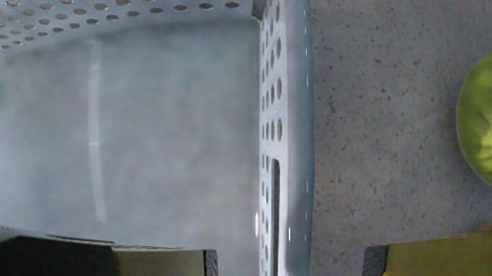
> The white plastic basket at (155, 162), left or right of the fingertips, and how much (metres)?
Left by 0.075 m
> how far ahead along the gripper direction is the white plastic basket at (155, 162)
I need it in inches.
About 3.0 in
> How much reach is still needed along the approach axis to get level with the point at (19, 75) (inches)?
About 2.7 in
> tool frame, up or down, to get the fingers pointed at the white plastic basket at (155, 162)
Up
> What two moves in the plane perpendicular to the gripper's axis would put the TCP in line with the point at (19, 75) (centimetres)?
Left by 20.3 cm and up by 10.0 cm
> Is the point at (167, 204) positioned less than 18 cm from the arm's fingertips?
Yes
